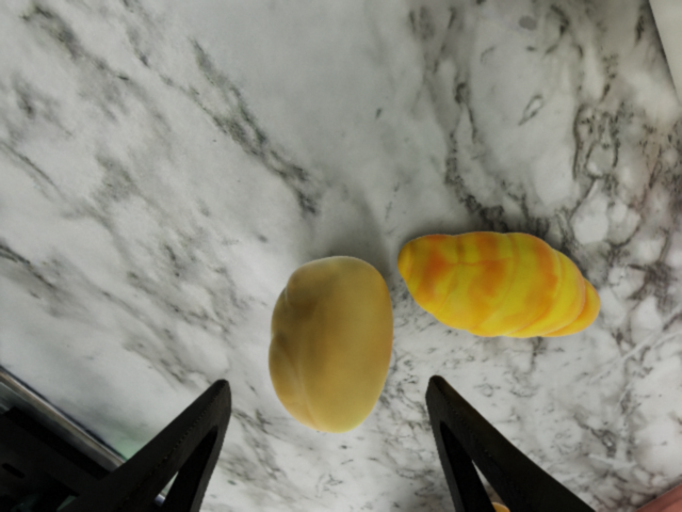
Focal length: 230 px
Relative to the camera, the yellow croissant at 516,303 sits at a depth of 4.7 inches.
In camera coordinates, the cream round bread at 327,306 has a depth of 3.4 inches.
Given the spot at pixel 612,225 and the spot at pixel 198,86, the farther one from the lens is the spot at pixel 612,225.
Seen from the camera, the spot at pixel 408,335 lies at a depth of 6.2 inches.
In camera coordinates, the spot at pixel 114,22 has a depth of 4.3 inches.
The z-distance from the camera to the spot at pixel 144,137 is 4.8 inches.
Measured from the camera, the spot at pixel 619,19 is 4.6 inches away.
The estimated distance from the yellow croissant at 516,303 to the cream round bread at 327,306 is 4.0 inches.
